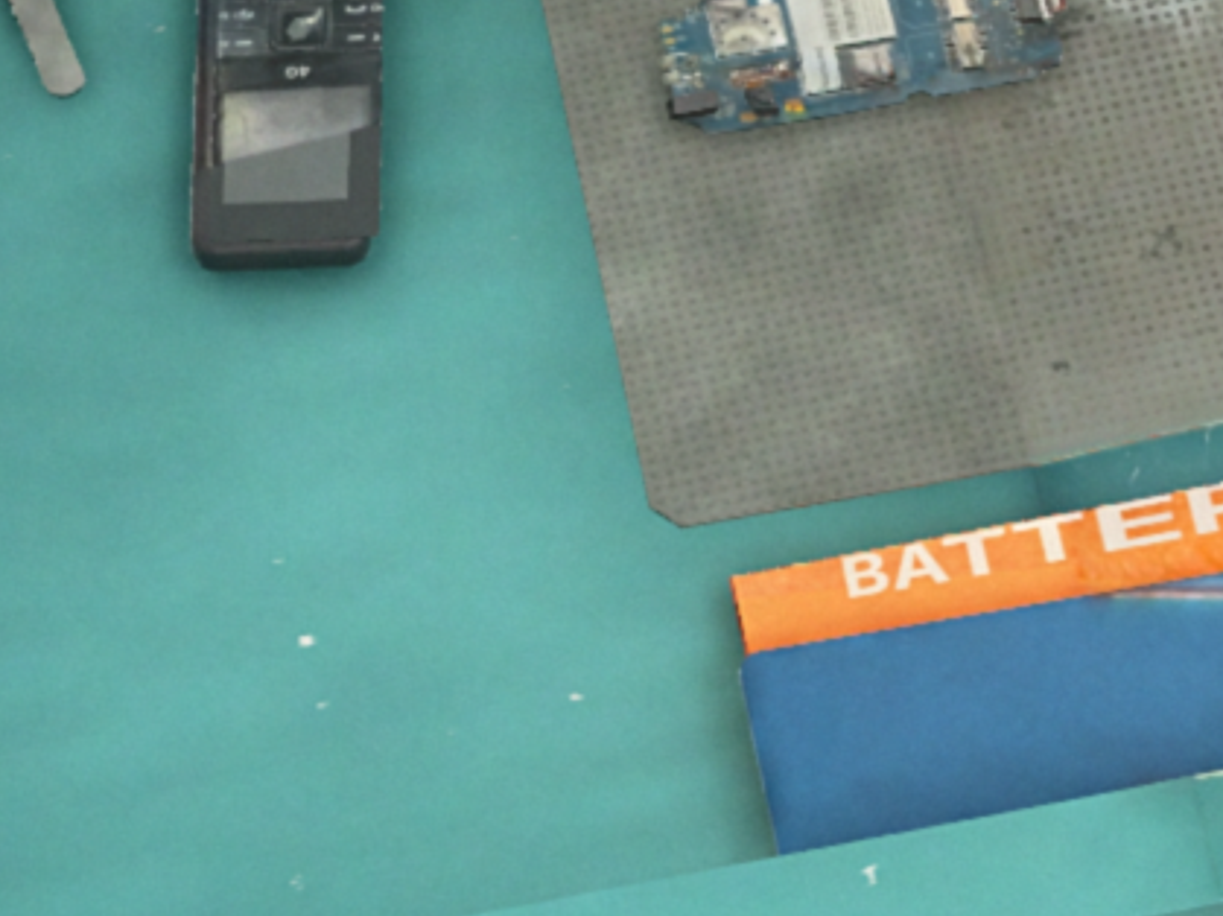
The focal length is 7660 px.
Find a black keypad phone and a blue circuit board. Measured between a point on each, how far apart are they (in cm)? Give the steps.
Black keypad phone: pixel (293, 39), depth ≈ 230.0 cm
Blue circuit board: pixel (847, 39), depth ≈ 231.7 cm
Difference in the image plane ≈ 16.6 cm
Depth difference = 231.7 - 230.0 = 1.7 cm
Straight-line distance = sqrt(difference in the image plane^2 + depth difference^2) = sqrt(16.6^2 + 1.7^2) = 16.7 cm
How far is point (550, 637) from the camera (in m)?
2.214
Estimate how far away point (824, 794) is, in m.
2.158
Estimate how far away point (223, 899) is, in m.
2.167
